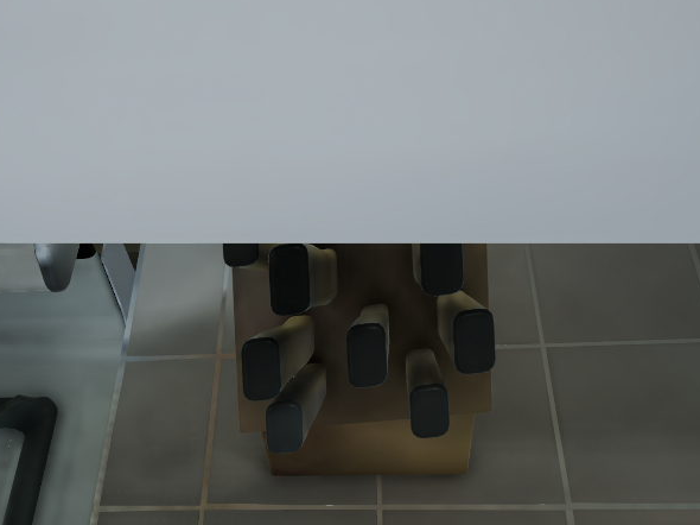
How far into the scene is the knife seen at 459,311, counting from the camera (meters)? It's roughly 0.317 m from the lens.
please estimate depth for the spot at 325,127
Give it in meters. 0.169 m, roughly.
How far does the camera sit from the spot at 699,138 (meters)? About 0.173 m.
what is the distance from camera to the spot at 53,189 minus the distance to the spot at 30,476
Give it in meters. Something like -0.420 m.
